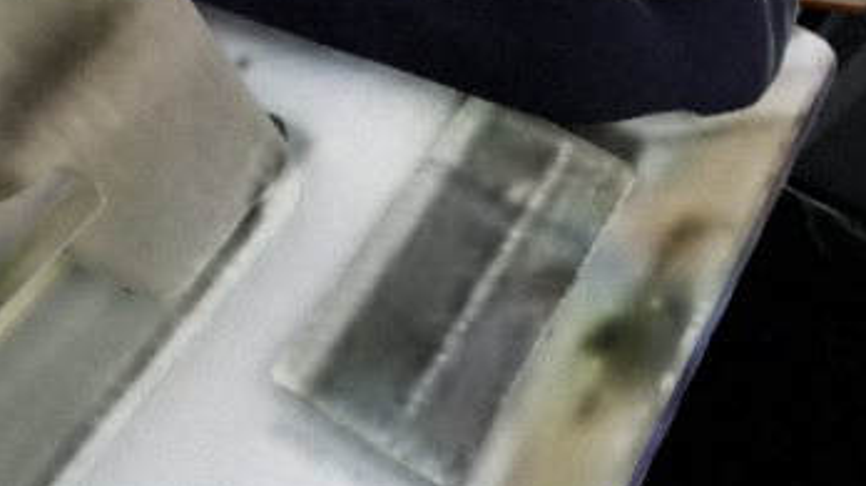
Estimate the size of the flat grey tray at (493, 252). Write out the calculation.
True span ≈ 11.2 cm
Edges: (358, 436), (557, 125)
Span in the image = √((557 − 358)² + (436 − 125)²) = 369 px
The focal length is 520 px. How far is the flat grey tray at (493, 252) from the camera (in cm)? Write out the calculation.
Depth = focal length × true span ÷ span in the image = 520 × 11.2 ÷ 369 = 15.8 cm
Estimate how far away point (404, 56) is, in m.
0.168
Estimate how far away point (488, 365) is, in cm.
14.4
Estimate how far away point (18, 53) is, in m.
0.096
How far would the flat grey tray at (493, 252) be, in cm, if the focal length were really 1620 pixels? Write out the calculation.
Depth = focal length × true span ÷ span in the image = 1620 × 11.2 ÷ 369 = 49.2 cm
